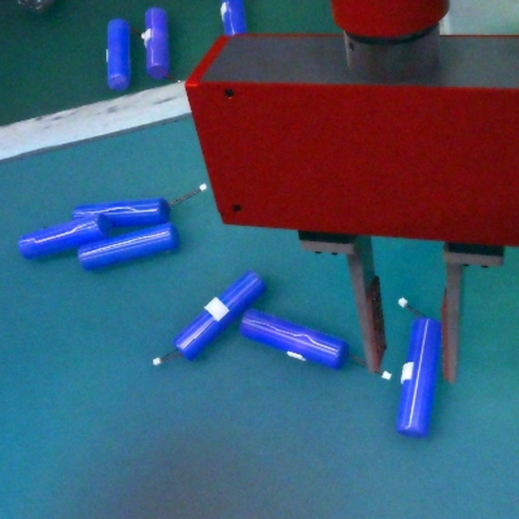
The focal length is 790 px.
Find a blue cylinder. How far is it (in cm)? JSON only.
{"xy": [158, 244], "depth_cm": 52.7}
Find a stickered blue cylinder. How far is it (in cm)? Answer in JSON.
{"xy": [418, 411], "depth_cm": 43.3}
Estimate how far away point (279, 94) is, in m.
0.306
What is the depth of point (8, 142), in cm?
62.1
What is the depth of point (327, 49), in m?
0.320
